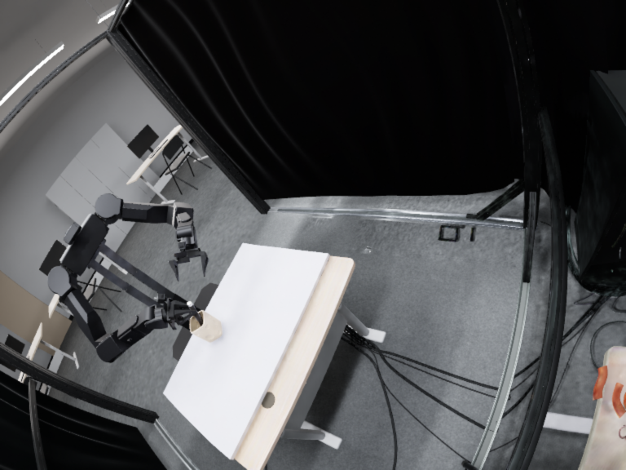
If you measured from the camera, how much farther would pixel (519,253) be than pixel (507,82)? (in metres) 0.28 m
I'd like the distance from the camera to pixel (327,218). (in metres) 2.14 m
Calculate the distance from the beige square cup at (209,327) to the white board at (253,300). (in metres) 0.20 m
What's the distance to the beige square cup at (209,327) from the camera position? (in metres) 0.99 m
Can you tell how far pixel (425,286) is from the camera? (in metres) 1.42 m
Estimate the distance from the camera to the white board at (253,300). (in metres) 1.07 m
i need the depth for pixel (302,114)
(in metres) 1.56 m
